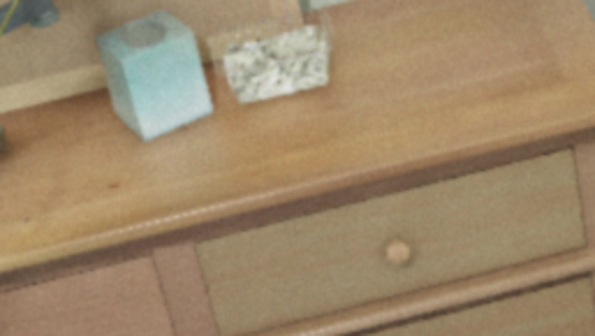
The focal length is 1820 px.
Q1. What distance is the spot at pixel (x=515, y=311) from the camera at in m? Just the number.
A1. 2.69

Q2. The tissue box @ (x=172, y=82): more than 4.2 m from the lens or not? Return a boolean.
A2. false

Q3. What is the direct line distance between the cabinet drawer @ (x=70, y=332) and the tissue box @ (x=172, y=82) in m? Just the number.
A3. 0.38

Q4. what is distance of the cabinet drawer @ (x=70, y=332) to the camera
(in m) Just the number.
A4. 2.59

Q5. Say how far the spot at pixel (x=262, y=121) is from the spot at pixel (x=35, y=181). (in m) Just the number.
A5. 0.33

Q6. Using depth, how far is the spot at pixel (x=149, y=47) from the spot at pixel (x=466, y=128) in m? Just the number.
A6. 0.46

